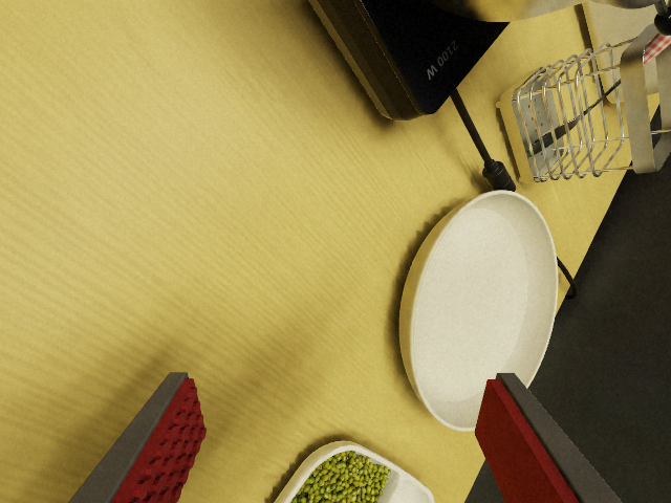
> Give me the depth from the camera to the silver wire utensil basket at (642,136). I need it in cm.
22.7
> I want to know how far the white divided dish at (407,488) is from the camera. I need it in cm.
27.0
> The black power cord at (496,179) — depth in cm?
26.2
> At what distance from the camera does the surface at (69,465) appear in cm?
14.9
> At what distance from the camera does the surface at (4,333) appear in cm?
13.3
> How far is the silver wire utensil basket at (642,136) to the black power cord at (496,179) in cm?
9.9
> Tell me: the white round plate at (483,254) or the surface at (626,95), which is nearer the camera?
surface at (626,95)
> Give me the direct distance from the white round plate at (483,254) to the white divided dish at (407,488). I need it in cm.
22.3
